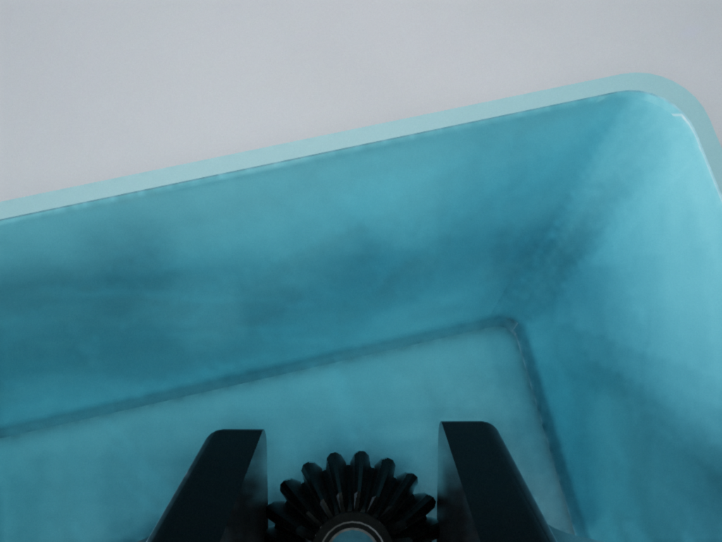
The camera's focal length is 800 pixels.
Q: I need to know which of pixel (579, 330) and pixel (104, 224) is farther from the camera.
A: Pixel (579, 330).
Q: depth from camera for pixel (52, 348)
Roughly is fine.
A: ~10 centimeters.
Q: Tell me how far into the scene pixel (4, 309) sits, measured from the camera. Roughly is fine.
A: ~9 centimeters.
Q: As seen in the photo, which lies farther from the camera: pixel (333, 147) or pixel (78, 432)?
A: Pixel (78, 432).
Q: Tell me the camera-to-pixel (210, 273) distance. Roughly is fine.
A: ~9 centimeters.
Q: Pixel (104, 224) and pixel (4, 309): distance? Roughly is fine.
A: ~2 centimeters.
